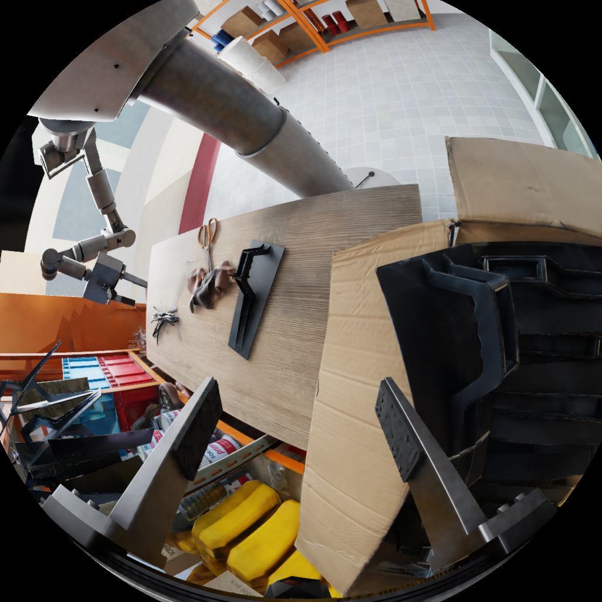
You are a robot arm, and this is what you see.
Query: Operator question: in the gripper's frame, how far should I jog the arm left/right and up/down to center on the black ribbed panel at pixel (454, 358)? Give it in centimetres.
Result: right 14.0 centimetres; down 1.3 centimetres
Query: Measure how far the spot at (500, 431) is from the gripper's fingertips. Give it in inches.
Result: about 10.6 inches
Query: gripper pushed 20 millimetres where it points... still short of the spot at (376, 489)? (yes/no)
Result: yes
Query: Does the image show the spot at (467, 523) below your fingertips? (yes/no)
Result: yes
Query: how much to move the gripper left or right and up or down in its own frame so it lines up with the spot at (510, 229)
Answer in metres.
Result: right 0.225 metres; up 0.113 metres
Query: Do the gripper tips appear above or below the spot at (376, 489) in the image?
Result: above
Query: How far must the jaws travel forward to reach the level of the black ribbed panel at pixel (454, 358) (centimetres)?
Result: about 5.4 centimetres
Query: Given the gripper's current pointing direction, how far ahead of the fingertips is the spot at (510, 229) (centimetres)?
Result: about 7.9 centimetres
